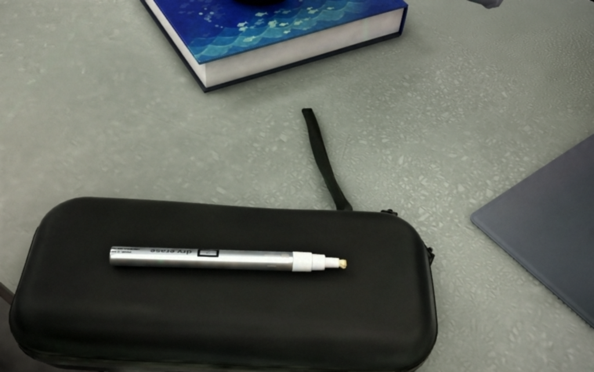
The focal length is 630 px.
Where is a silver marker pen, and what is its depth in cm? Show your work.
Location: (185, 259)
Opposite edges: (109, 256), (346, 263)
Size in pixels = sqrt((346 - 109)^2 + (263 - 256)^2) = 237 px
Physical size: about 12.8 cm
Distance from the camera = focal length * physical size / size in pixels = 630 * 12.8 / 237 = 34.0 cm
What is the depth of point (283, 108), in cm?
52.3
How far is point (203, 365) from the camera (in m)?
0.331
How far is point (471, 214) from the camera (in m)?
0.457
